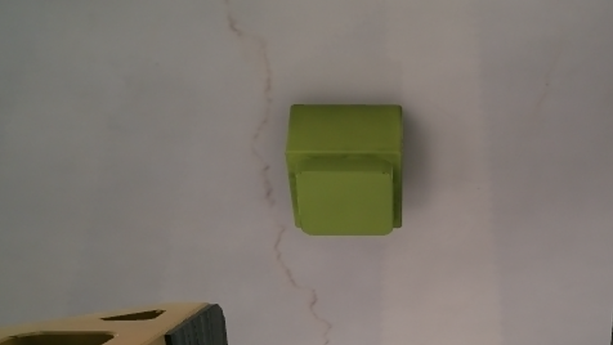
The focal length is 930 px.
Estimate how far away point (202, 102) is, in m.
0.26
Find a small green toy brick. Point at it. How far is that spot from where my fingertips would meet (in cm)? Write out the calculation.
Where the fingertips would meet: at (421, 326), depth ≈ 12.4 cm
Small green toy brick: at (340, 174), depth ≈ 25.2 cm
Forward = object depth − fingertip depth = 25.2 − 12.4 = 12.8 cm
Right of the fingertips ≈ -2.1 cm
Down from the fingertips ≈ -3.4 cm
Distance = √(forward² + right² + down²) = √(12.8² + (-2.1)² + (-3.4)²) = 13.4 cm
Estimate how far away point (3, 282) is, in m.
0.33
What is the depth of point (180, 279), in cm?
32.8
